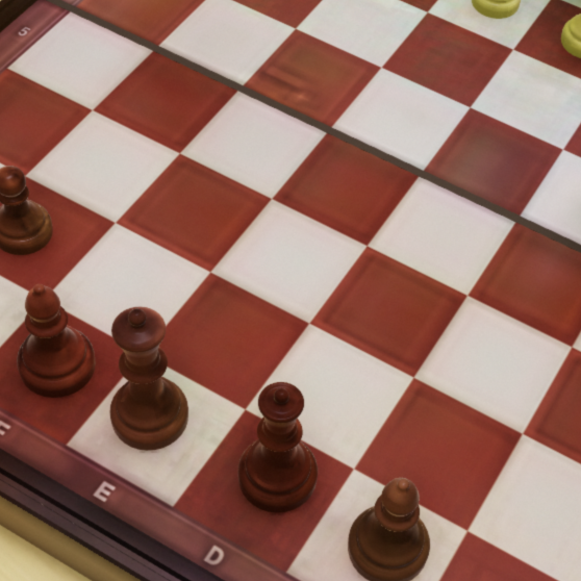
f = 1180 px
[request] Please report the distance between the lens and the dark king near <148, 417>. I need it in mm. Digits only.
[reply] 229
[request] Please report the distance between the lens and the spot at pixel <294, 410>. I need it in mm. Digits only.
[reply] 206
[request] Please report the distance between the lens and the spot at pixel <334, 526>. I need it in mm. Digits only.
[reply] 225
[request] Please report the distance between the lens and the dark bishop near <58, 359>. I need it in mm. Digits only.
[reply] 235
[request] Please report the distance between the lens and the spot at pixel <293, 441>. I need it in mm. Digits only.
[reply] 214
